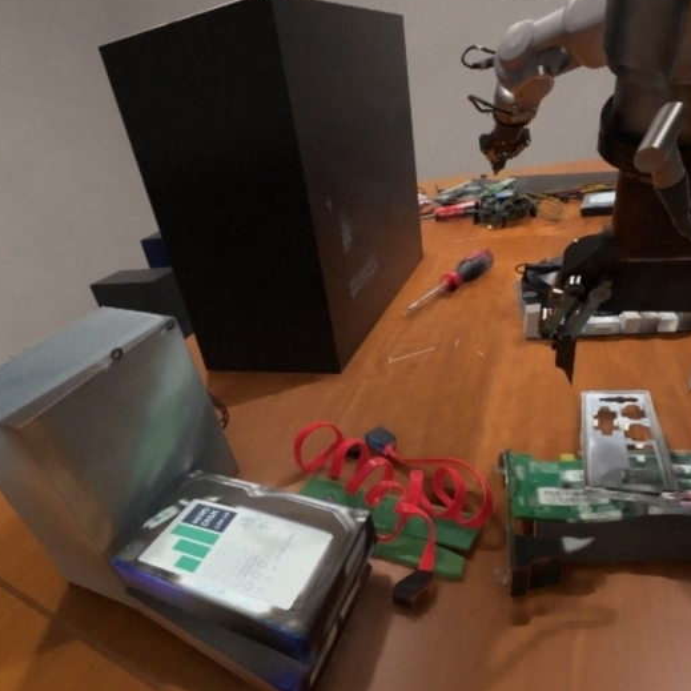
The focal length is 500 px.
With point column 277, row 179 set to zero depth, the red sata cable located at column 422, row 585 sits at -0.204 metres.
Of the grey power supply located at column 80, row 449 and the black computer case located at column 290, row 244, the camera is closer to the grey power supply.
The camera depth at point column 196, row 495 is 0.329 metres.
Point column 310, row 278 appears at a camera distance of 0.520 metres.
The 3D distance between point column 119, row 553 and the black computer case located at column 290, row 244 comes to 0.329 metres.
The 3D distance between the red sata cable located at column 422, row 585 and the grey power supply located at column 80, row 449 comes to 0.216 metres.
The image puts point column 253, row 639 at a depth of 0.246 metres.
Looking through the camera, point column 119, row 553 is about 0.287 metres away.
